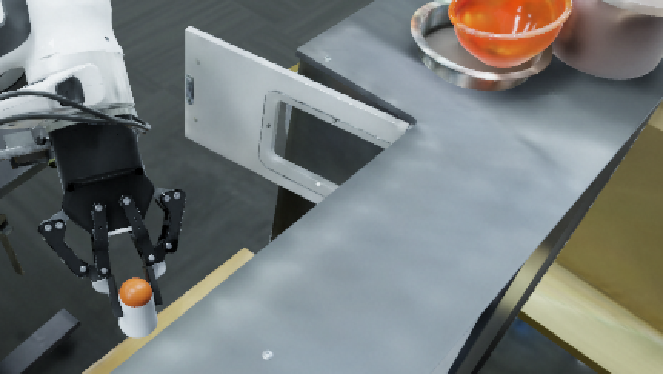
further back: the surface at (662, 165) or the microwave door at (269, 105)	the surface at (662, 165)
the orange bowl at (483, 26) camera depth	741 mm
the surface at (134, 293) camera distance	584 mm
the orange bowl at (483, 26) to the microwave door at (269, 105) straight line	230 mm
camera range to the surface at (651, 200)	1123 mm
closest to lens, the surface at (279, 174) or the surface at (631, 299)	the surface at (279, 174)
